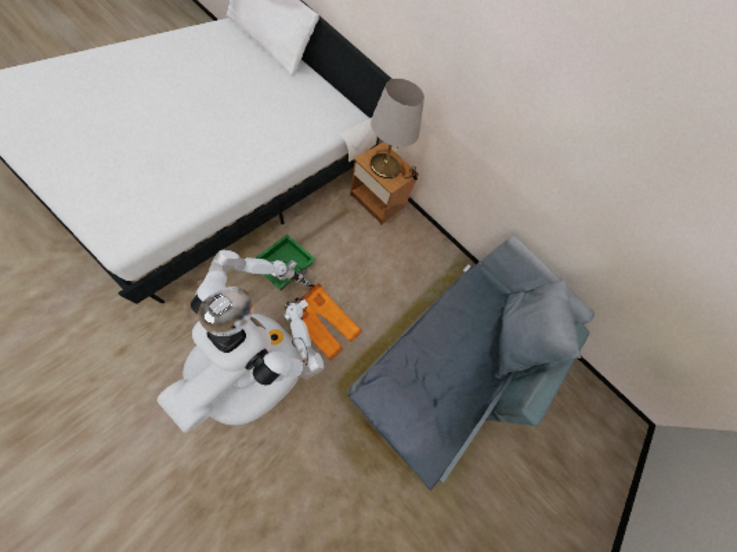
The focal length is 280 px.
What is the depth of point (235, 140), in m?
1.839
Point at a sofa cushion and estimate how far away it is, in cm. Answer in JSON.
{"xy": [521, 335], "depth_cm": 178.7}
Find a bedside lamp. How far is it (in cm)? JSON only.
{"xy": [389, 112], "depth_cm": 166.3}
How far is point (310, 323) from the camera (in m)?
2.011
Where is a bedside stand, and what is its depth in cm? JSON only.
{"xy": [382, 190], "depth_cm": 216.8}
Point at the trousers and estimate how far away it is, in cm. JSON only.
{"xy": [317, 303], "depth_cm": 206.9}
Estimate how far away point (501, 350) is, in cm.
191.0
